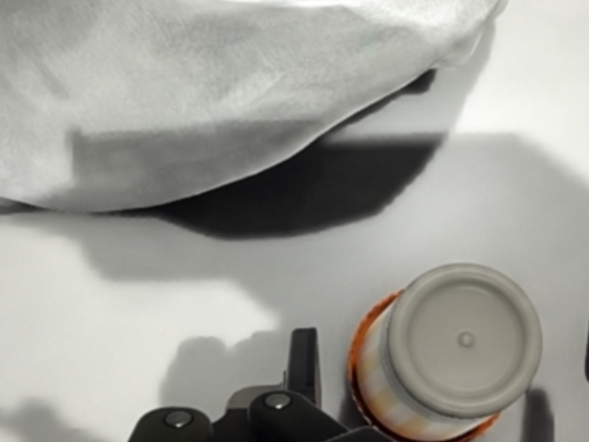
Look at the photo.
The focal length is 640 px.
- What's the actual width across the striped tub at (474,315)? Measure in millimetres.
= 36
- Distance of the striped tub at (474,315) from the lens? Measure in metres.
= 0.148
